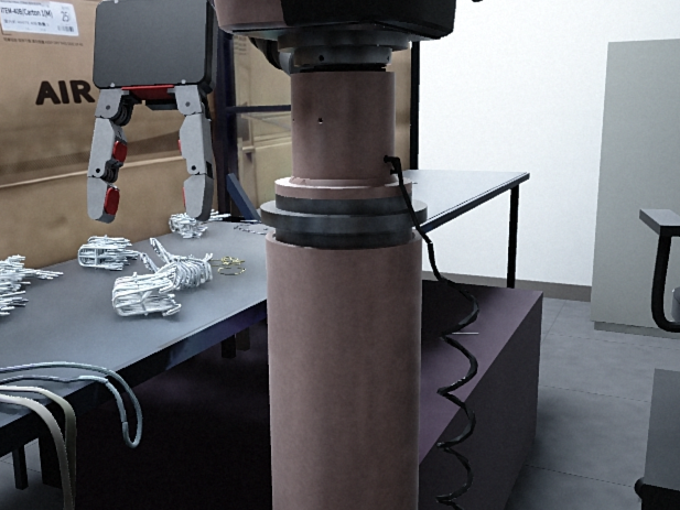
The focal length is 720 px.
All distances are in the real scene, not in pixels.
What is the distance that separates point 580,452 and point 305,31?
176.8 cm

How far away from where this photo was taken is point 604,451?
2070 millimetres

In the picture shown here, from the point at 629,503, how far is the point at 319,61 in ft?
5.166

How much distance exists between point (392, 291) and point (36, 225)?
62.3 centimetres

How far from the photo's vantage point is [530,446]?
2.094 m

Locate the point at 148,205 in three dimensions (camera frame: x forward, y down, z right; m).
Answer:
(1.269, -0.088, -0.342)

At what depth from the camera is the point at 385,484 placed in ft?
2.308

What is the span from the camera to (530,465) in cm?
198.7

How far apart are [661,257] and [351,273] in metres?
1.339

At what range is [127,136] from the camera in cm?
120.7

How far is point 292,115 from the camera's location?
2.239ft

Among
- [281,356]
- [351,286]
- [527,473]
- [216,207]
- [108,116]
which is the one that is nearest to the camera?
[351,286]

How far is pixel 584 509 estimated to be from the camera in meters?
1.775

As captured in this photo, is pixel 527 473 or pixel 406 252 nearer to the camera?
pixel 406 252

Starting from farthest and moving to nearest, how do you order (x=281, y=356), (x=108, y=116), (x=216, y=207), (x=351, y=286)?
(x=216, y=207)
(x=108, y=116)
(x=281, y=356)
(x=351, y=286)

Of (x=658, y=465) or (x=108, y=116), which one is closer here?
(x=658, y=465)

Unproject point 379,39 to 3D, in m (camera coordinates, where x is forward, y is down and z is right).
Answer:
(0.633, -0.189, 0.035)

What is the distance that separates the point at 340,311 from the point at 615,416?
6.247 ft

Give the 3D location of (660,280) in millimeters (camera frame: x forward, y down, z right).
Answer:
(1764, 61, 769)

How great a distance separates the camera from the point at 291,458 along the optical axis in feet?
2.326

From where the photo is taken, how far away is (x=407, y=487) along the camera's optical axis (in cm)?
72.7

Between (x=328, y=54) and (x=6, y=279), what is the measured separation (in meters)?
0.552

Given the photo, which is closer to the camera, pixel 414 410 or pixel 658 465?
pixel 658 465
